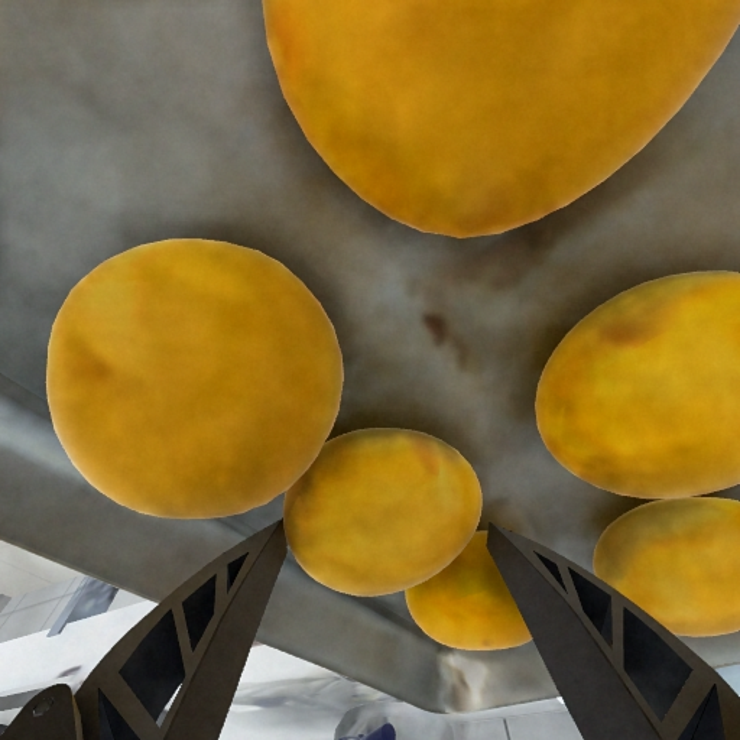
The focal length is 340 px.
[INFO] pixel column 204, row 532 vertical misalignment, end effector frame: down: 2 centimeters
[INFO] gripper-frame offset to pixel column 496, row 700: right: 7 centimeters, then down: 17 centimeters, then forward: 5 centimeters
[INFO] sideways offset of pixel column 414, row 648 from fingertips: right: 2 centimeters
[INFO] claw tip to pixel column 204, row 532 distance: 9 centimeters
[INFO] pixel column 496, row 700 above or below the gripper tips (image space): below
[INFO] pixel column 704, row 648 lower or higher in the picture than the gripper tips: lower
